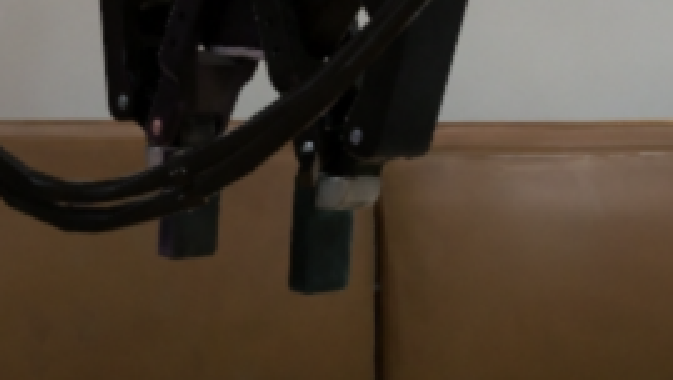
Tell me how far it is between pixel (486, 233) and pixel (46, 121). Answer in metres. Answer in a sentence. As the crow flies, pixel (486, 233) to pixel (46, 121) is 0.6 m.
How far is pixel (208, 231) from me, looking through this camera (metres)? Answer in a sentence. Relative to the camera, pixel (208, 231) sits at a depth of 0.4 m.
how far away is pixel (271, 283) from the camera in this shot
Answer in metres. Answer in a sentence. The distance between the lens and pixel (271, 283) is 1.4 m.
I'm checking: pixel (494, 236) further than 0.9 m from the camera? Yes.
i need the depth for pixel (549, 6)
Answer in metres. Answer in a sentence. Pixel (549, 6) sits 1.5 m from the camera.
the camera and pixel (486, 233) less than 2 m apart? Yes.
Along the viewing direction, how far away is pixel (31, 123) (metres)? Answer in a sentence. In camera coordinates, pixel (31, 123) has a depth of 1.5 m.
